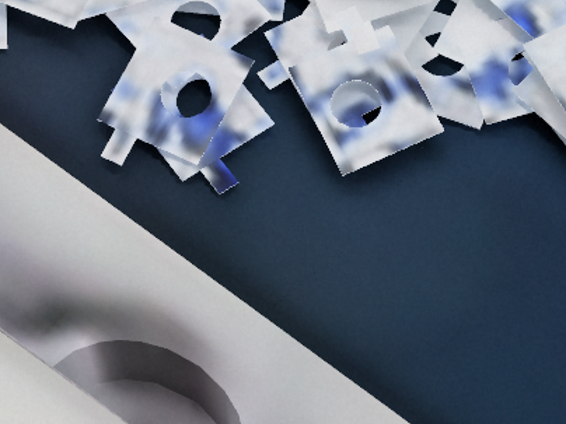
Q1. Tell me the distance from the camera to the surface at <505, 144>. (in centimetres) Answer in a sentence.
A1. From the viewpoint of this photo, the surface at <505, 144> is 40.3 centimetres away.

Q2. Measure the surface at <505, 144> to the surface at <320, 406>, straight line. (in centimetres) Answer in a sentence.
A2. A straight line from the surface at <505, 144> to the surface at <320, 406> would be 4.8 centimetres long.

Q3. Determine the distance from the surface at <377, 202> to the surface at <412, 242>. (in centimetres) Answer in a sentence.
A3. Taking depth into account, the surface at <377, 202> and the surface at <412, 242> are 0.7 centimetres apart.

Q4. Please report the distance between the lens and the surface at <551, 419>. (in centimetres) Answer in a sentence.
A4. In this image, the depth of the surface at <551, 419> is roughly 38.6 centimetres.

